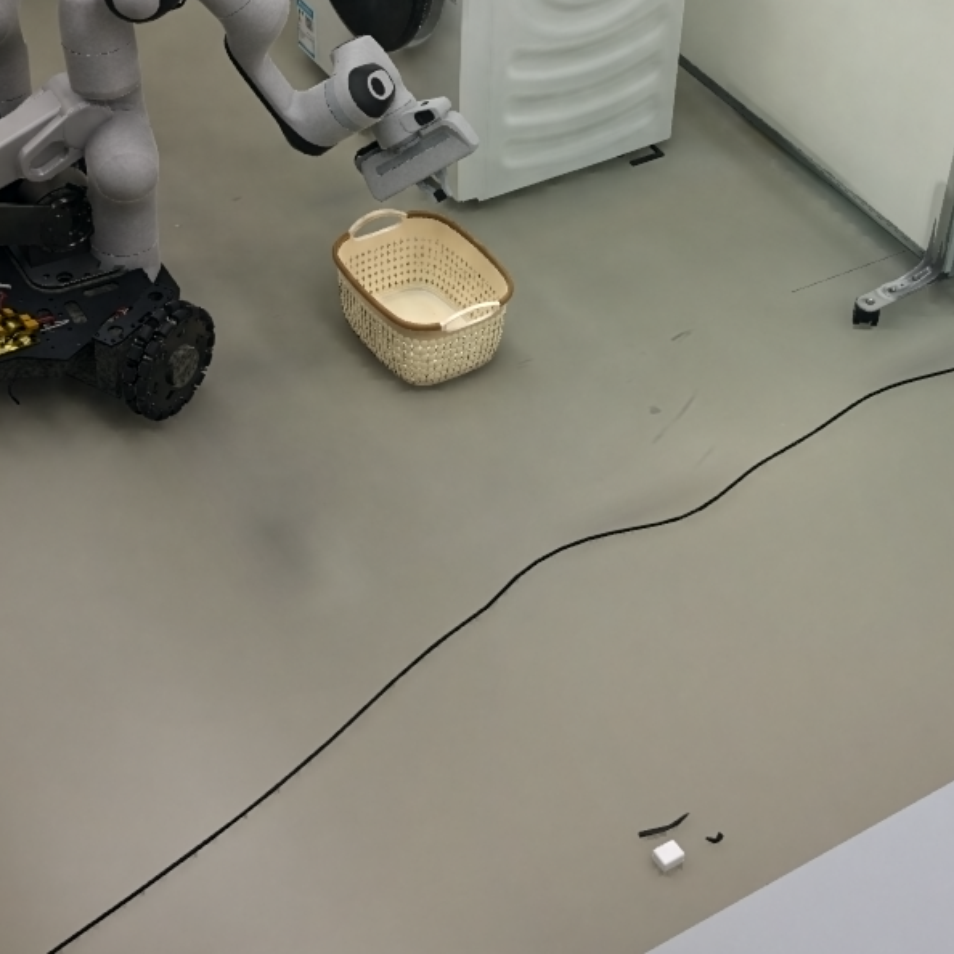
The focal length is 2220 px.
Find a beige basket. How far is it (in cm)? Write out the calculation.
Pixel: (418, 352)
Endpoints: (353, 224), (489, 361)
Apparent size = sqrt((489 - 353)^2 + (361 - 224)^2) = 193 px
Real size ≈ 32.6 cm
Distance = focal length * real size / apparent size = 2220 * 32.6 / 193 = 375.0 cm
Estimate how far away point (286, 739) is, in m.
3.082
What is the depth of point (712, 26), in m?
4.309
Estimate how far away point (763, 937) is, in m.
1.989
